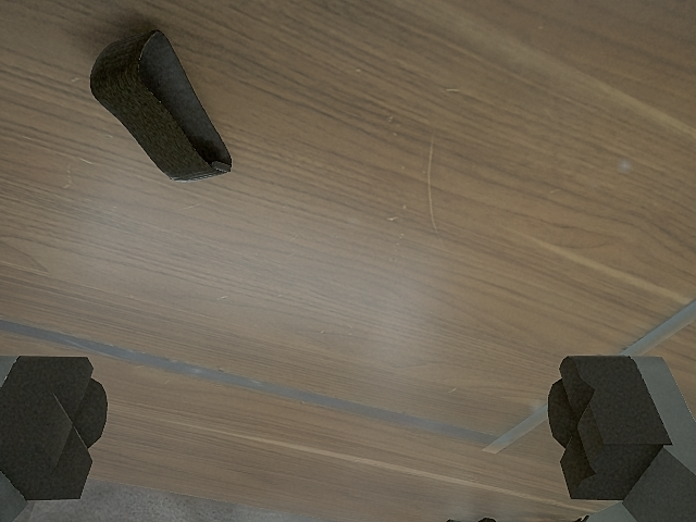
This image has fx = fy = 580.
the point at column 550, row 228 distance from viewpoint	0.379 m
the point at column 434, row 372 observed depth	0.501 m
Distance (the point at column 33, row 337, the point at column 73, row 239)	0.130 m
d(the point at column 154, row 298, the point at column 232, row 400)	0.150 m
